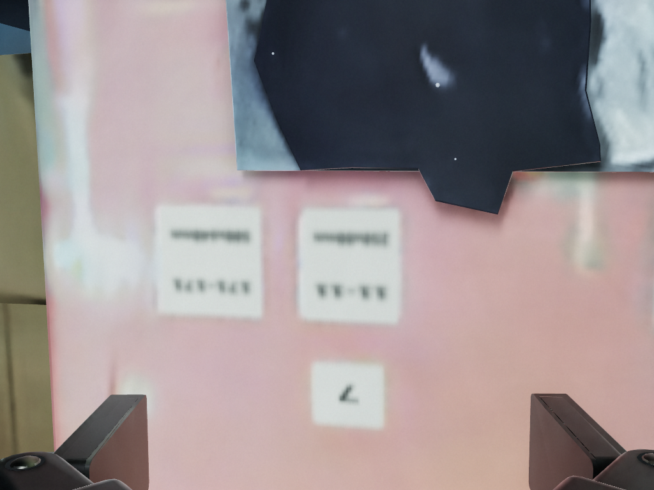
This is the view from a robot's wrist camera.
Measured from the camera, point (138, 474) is 14.8 centimetres away.
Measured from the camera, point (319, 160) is 26.1 centimetres away.
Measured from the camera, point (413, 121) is 25.1 centimetres away.
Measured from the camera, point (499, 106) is 24.3 centimetres away.
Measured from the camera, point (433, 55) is 24.7 centimetres away.
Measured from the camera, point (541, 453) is 14.8 centimetres away.
